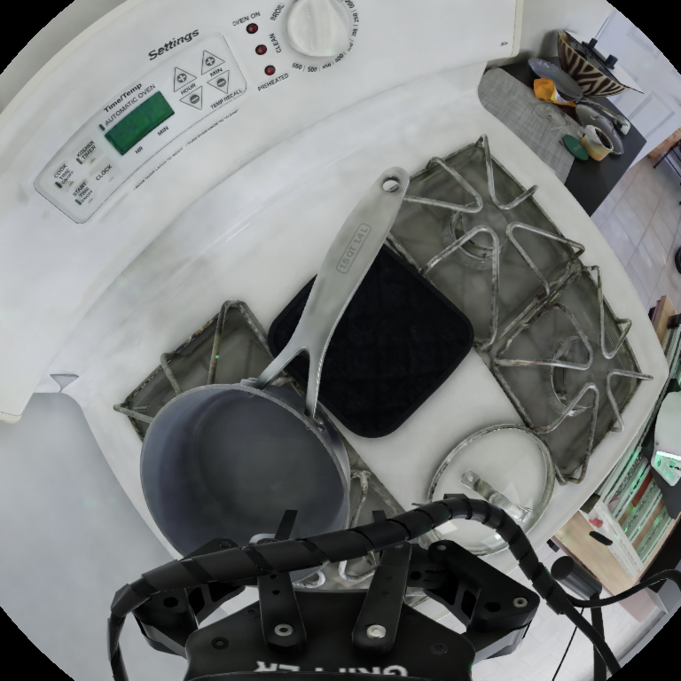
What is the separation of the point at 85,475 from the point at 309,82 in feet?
1.648

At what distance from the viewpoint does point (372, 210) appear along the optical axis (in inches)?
6.61

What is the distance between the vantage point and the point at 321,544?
2.98 inches

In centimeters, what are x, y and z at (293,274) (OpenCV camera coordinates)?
(-5.1, -7.3, 32.1)

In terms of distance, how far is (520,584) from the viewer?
65 mm

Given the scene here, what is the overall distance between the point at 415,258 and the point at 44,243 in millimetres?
364

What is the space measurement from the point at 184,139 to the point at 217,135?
0.024 metres

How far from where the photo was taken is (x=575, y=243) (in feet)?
0.901

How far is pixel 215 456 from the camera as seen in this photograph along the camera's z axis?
0.265 metres

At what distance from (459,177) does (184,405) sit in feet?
1.184

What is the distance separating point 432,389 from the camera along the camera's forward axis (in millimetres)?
289

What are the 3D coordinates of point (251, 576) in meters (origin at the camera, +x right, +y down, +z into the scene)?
(-0.025, 0.067, 0.063)

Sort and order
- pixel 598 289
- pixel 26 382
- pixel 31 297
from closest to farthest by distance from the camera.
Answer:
pixel 31 297
pixel 26 382
pixel 598 289

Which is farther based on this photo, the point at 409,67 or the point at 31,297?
the point at 409,67

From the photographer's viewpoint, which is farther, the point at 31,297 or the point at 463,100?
the point at 463,100

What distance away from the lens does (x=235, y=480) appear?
261mm

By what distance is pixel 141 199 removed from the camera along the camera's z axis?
0.161 m
